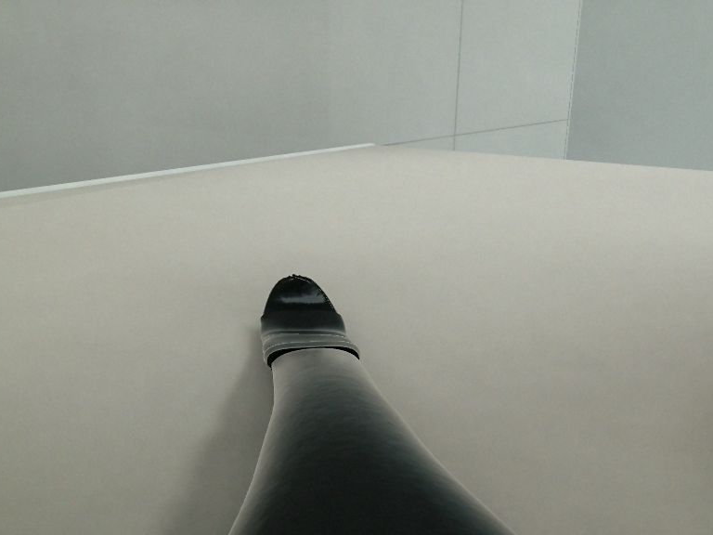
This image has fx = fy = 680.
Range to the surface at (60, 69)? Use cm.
33.0 cm

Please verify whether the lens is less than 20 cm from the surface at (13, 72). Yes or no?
no

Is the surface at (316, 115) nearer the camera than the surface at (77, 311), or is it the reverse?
the surface at (77, 311)

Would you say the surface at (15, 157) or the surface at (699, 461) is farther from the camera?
the surface at (15, 157)

